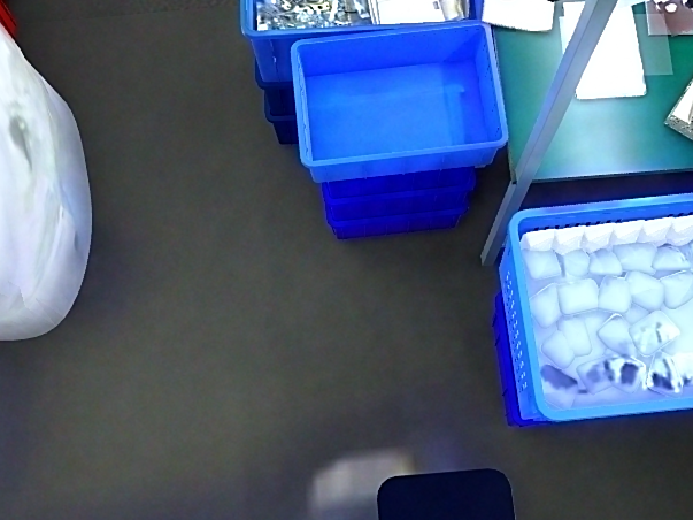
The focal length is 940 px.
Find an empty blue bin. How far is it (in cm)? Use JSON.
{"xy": [453, 70], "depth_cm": 243.1}
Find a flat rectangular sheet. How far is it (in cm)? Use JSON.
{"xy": [626, 84], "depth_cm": 224.3}
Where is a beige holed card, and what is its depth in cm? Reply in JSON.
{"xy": [524, 9], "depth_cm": 231.8}
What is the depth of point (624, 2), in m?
2.142
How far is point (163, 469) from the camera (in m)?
2.738
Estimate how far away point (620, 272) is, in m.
2.137
